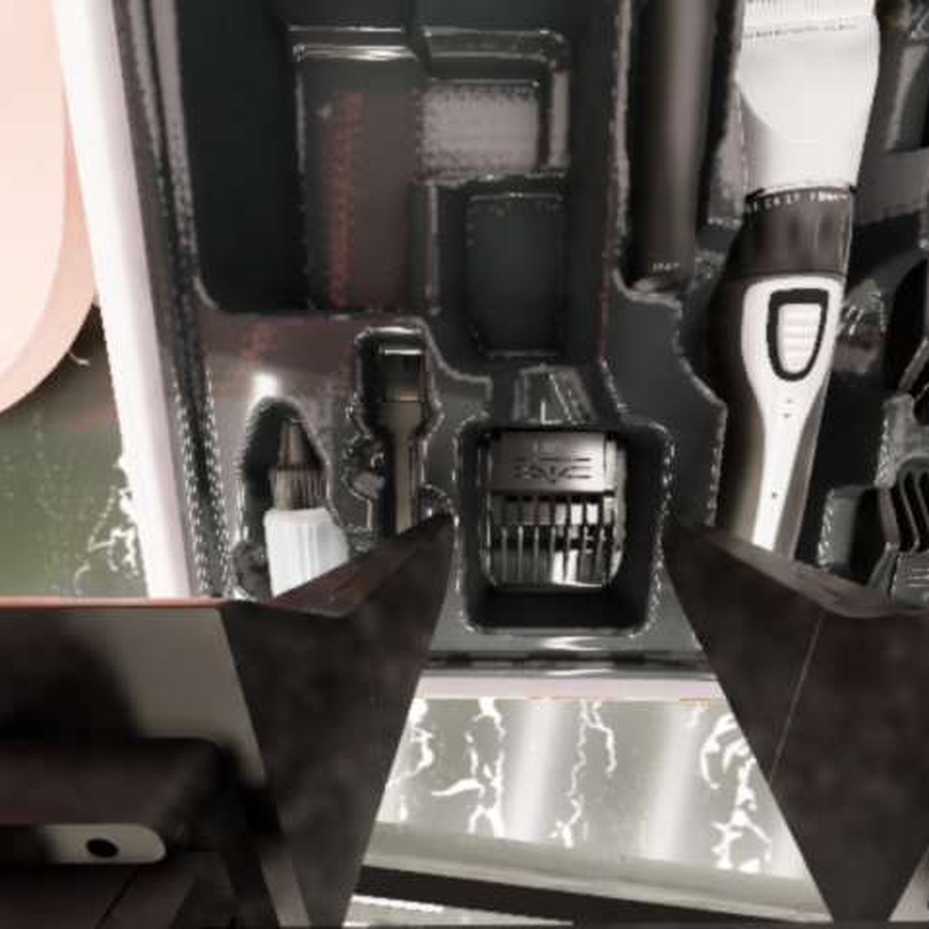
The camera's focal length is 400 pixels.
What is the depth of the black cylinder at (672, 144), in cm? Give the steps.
Physical size ≈ 1.8 cm
Edges: (633, 142), (704, 147)
Size in the image = sqrt((704 - 633)^2 + (147 - 142)^2) = 71 px
Distance = focal length * physical size / size in the image = 400 * 1.8 / 71 = 10.1 cm
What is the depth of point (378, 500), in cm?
11.1
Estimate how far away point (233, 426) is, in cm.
10.6
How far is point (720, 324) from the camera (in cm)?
11.6
